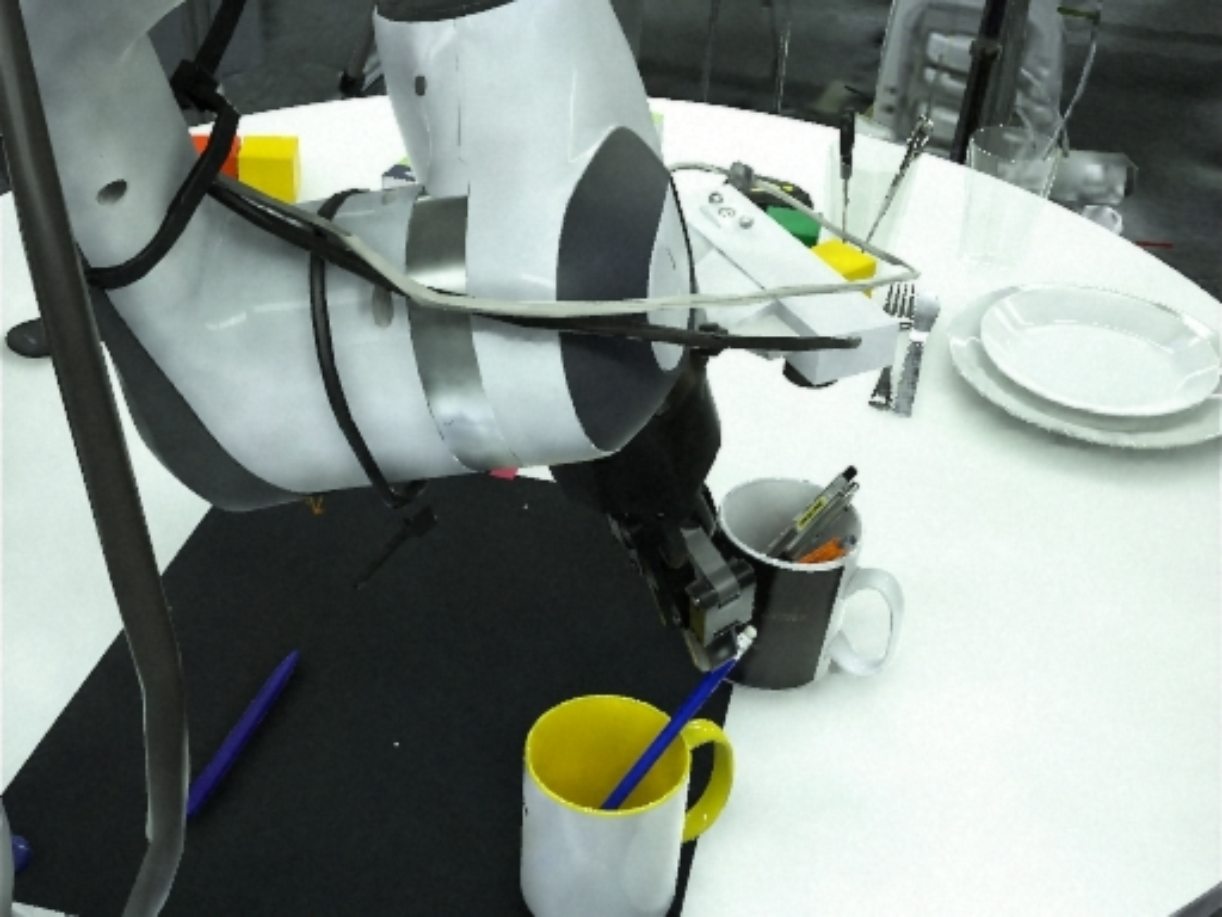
> Quick check: width of the empty clear glass at pixel (1010, 154)? [meters]
roughly 0.07 meters
> hey which is further back, the blue pen at pixel (218, 770) or the small white plate at pixel (1079, 349)
The small white plate is further away.
> Which sits closer to the camera, the silver knife at pixel (924, 323) or the silver black pen at pixel (843, 500), in this frame?
The silver black pen is closest.
